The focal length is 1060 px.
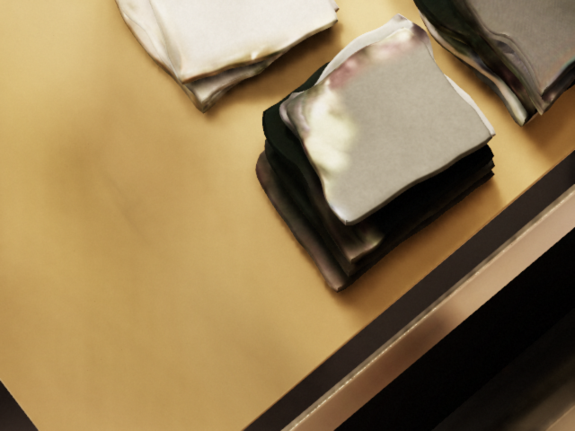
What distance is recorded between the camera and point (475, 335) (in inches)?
69.93

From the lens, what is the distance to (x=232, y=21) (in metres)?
1.071

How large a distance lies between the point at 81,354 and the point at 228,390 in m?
0.152

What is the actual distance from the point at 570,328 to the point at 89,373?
808 mm

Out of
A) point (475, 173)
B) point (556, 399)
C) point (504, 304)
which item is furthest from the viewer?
point (504, 304)

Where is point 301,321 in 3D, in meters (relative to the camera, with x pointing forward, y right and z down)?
(1.055, 0.014, 0.106)

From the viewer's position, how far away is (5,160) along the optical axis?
1.093 m

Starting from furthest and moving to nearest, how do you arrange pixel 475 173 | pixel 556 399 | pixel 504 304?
pixel 504 304 → pixel 556 399 → pixel 475 173

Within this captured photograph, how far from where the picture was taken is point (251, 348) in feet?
3.455

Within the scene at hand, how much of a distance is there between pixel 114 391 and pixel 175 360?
68 millimetres

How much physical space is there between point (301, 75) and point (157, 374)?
33.7cm

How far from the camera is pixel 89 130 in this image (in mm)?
1094

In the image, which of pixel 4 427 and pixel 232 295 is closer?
pixel 232 295

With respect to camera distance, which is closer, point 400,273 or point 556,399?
point 400,273

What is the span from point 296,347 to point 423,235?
170 millimetres

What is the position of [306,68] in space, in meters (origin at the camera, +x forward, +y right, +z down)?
(1.094, 0.020, -0.151)

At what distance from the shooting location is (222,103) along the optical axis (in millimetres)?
1092

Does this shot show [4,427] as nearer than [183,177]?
No

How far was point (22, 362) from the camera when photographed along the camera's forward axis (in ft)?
3.481

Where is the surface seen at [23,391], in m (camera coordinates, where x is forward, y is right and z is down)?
(1.057, -0.263, 0.175)

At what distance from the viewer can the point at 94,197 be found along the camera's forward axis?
1083mm

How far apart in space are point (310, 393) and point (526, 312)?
0.387 meters

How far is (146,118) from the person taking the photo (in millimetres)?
1093
